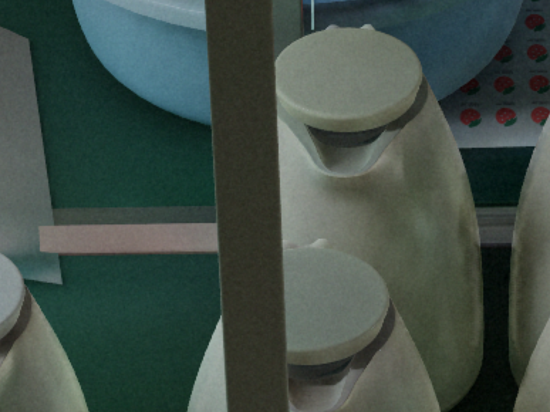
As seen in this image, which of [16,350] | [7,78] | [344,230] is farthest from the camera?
[7,78]

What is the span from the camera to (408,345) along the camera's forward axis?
214.4 cm

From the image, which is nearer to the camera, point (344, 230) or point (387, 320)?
point (387, 320)

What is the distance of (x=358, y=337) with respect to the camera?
210.3 centimetres

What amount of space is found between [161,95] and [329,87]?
1.045ft

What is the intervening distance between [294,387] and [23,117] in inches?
21.16

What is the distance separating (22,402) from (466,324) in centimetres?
32.0

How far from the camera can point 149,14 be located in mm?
2468

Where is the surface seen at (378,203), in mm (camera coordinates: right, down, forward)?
(57, -1, 2267)

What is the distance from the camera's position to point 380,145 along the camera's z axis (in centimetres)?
224.5

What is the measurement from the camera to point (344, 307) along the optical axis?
211.8 centimetres

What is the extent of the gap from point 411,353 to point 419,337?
172mm

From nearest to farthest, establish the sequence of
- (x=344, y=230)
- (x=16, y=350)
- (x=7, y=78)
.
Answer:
(x=16, y=350)
(x=344, y=230)
(x=7, y=78)

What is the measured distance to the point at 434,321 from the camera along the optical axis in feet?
7.60

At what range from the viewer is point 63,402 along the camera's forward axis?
2.16 m

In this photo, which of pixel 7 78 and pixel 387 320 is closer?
pixel 387 320

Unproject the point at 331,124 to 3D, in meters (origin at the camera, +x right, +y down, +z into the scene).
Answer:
(0.031, -0.045, 2.253)

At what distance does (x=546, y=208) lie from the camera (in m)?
2.29

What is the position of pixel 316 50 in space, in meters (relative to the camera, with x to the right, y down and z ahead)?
(0.023, -0.087, 2.294)

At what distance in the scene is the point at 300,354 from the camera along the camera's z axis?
82.60 inches

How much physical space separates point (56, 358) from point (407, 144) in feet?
0.80

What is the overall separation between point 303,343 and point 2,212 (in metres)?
0.47

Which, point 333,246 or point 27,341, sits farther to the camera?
point 333,246
